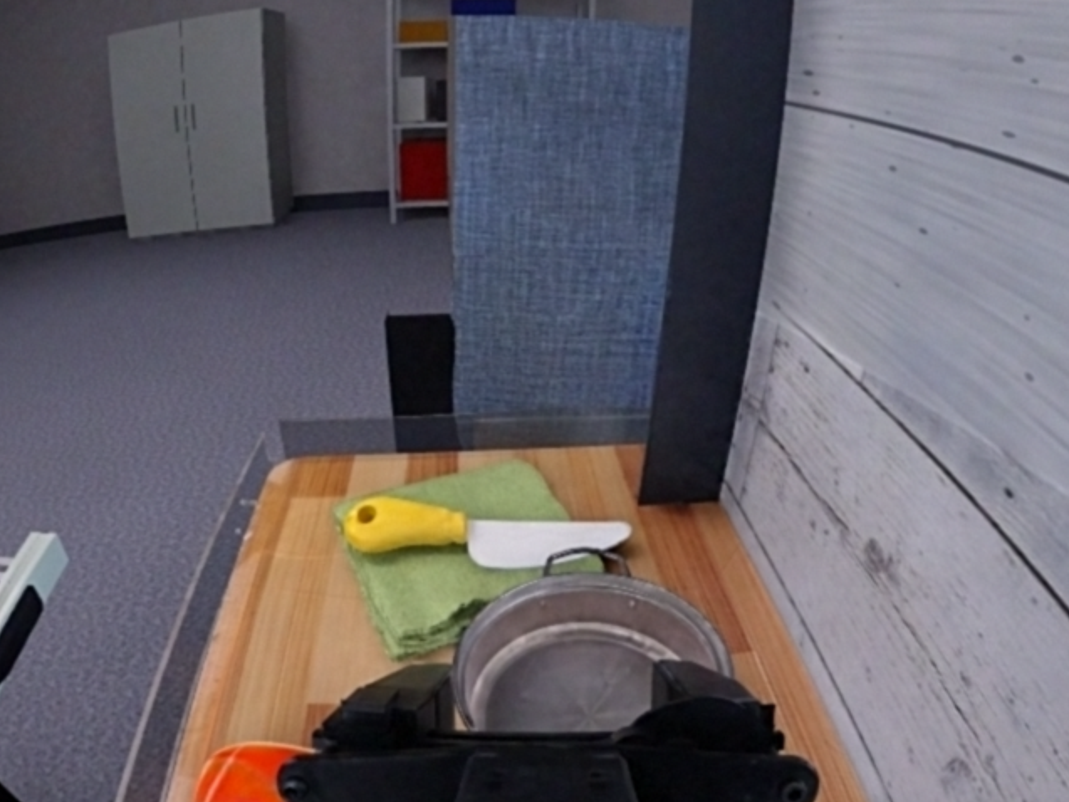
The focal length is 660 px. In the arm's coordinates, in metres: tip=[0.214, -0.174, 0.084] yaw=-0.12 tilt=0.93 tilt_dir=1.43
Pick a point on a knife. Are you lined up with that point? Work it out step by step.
Knife: at (511, 542)
Going straight down, the gripper lands at: (544, 795)
Offset right in the picture ≈ -0.017 m
Offset up in the picture ≈ 0.121 m
Picture right, in the arm's axes = (cos(yaw), sin(yaw)) = (cos(-0.12), sin(-0.12)) = (0.993, -0.120)
Picture up, in the arm's axes = (-sin(yaw), cos(yaw)) = (0.120, 0.993)
Move = offset right · picture right + offset up · picture up = -0.017 · (0.993, -0.120) + 0.121 · (0.120, 0.993) = (-0.002, 0.122) m
Target = tip + move = (0.214, -0.174) + (-0.002, 0.122) = (0.212, -0.052) m
Distance to move = √((-0.002)² + 0.122²) = 0.122 m
Lined up (within 0.02 m)? 0.122 ≥ 0.02, so no
